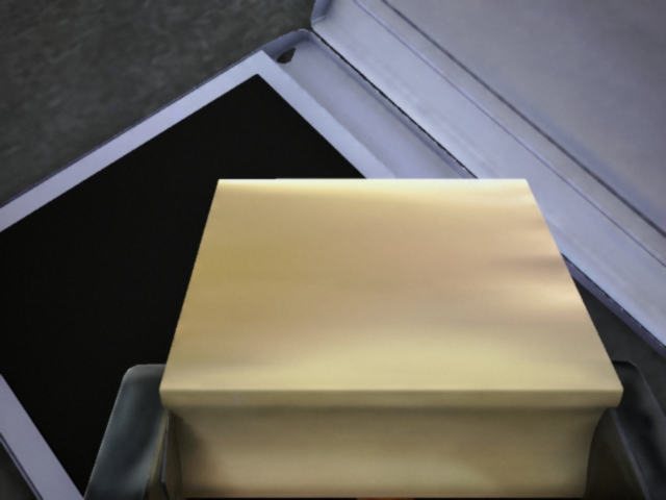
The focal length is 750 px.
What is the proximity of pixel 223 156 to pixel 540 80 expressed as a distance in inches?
3.00

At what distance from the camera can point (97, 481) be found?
0.075 meters

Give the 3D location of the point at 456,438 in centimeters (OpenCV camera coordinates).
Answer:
(1.4, 2.2, 8.8)

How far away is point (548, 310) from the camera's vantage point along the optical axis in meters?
0.093

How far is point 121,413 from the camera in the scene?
0.083 metres

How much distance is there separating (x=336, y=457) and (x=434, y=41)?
129 mm

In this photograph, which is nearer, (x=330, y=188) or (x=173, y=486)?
(x=173, y=486)

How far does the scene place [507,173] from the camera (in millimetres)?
184

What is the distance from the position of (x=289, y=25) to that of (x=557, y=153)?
0.086 m

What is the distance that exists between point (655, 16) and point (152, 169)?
114 mm

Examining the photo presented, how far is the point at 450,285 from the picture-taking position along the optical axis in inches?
3.84

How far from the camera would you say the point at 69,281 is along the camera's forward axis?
0.544ft

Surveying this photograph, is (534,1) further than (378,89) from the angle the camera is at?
No

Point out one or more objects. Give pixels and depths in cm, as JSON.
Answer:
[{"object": "beige block", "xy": [405, 335], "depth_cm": 8.9}]

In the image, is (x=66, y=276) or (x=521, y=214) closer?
(x=521, y=214)

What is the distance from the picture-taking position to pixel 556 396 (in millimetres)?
82

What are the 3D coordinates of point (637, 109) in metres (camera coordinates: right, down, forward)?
(0.061, -0.028, 0.151)

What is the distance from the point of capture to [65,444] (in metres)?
0.149
